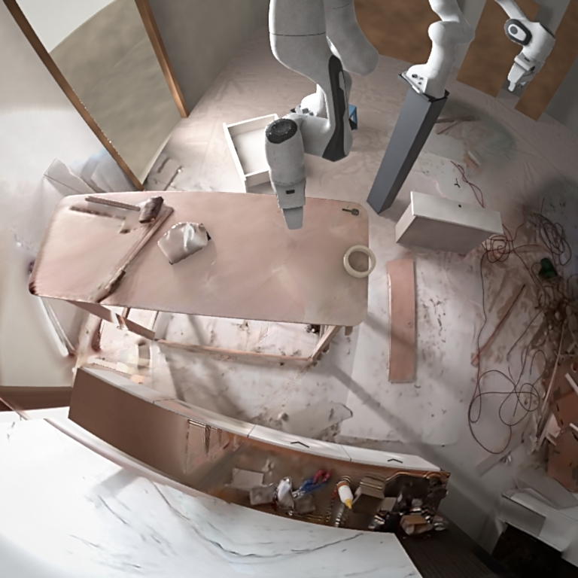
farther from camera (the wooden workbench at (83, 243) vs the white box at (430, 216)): The white box
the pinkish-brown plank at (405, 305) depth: 1.896 metres
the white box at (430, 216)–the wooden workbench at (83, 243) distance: 1.761 metres
